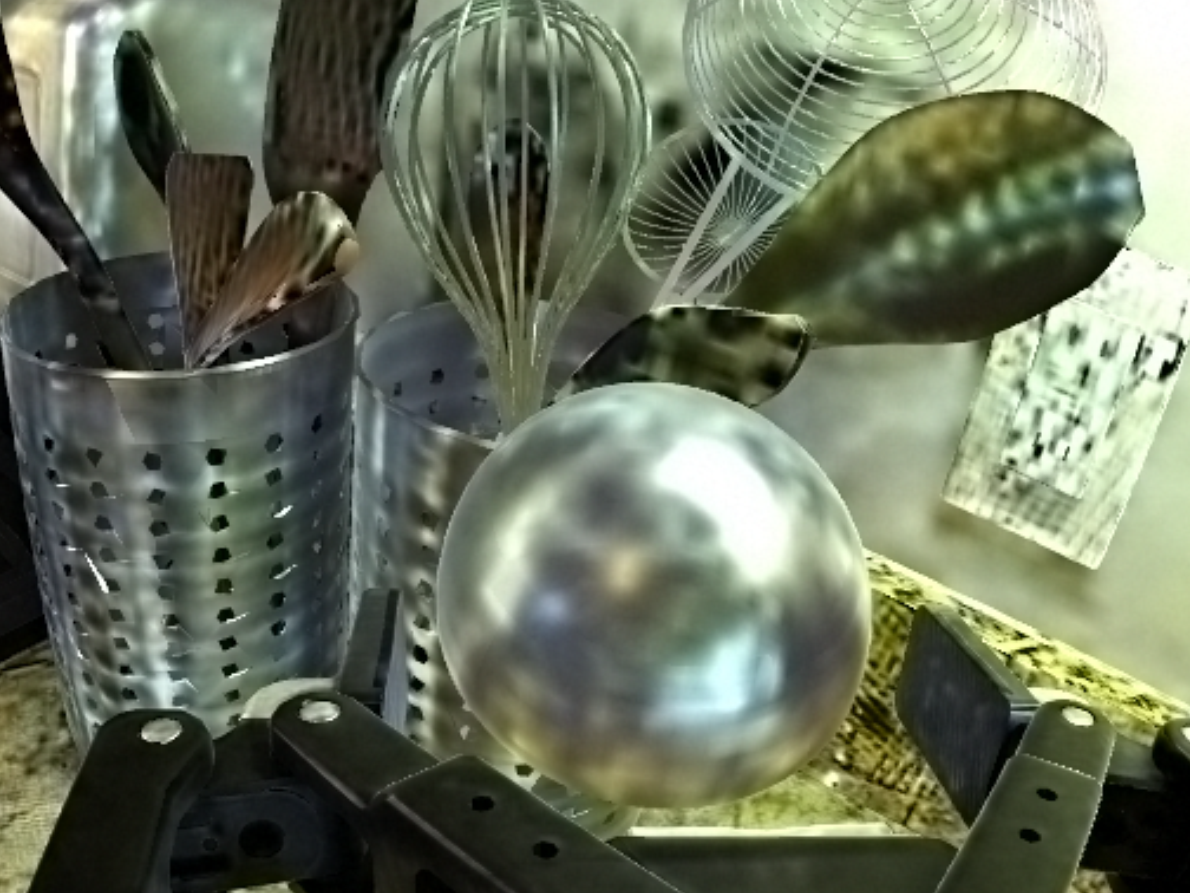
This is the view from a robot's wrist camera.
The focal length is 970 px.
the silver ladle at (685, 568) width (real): 0.078 m
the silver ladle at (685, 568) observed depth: 0.150 m
